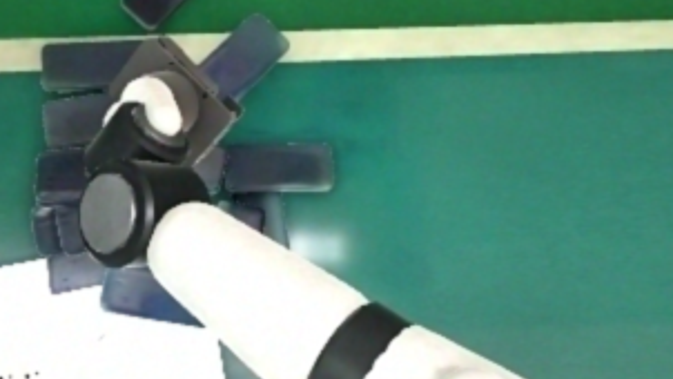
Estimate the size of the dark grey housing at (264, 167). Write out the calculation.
Actual size ≈ 11.7 cm
Opposite edges: (225, 167), (331, 167)
Size in the image = 331 - 225 = 106 px
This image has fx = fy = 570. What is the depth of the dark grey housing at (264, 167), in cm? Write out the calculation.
Depth = focal length * actual size / size in the image = 570 * 11.7 / 106 = 62.9 cm
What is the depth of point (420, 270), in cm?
62.6
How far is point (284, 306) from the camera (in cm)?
25.9
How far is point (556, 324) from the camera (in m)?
0.629
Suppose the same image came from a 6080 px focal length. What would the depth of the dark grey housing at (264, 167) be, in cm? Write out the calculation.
Depth = focal length * actual size / size in the image = 6080 * 11.7 / 106 = 671.1 cm
